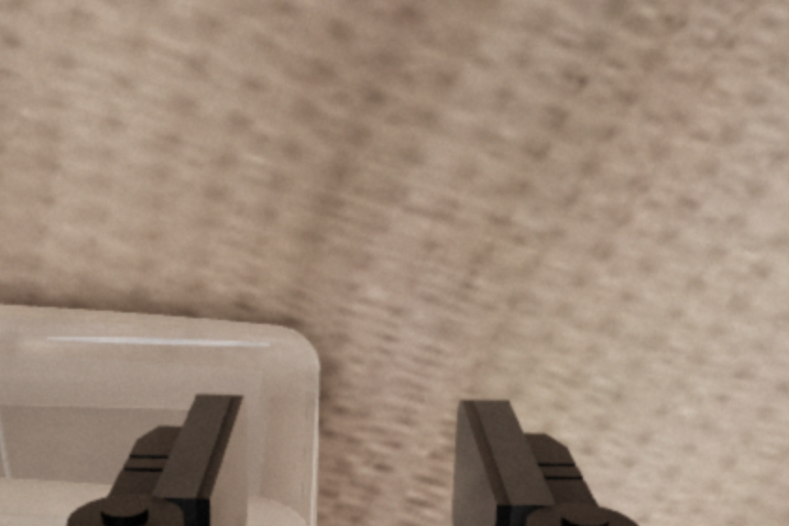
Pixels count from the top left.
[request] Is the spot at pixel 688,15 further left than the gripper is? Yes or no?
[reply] no
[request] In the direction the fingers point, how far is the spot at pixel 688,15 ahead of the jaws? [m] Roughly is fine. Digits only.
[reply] 0.07
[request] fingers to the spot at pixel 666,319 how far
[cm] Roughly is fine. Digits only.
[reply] 12
